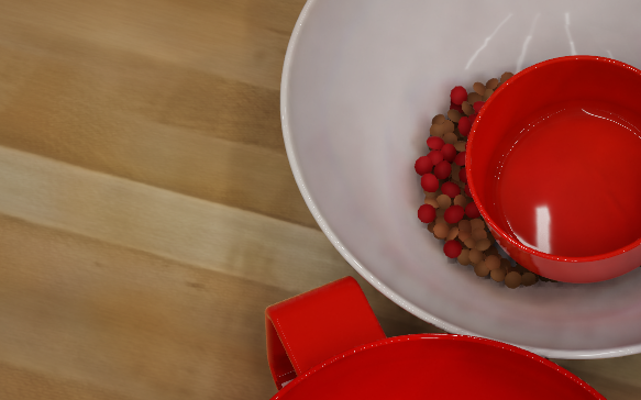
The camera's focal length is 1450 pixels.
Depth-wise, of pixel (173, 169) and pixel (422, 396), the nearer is pixel (422, 396).
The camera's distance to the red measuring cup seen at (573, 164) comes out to 51cm.
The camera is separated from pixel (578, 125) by 51cm.
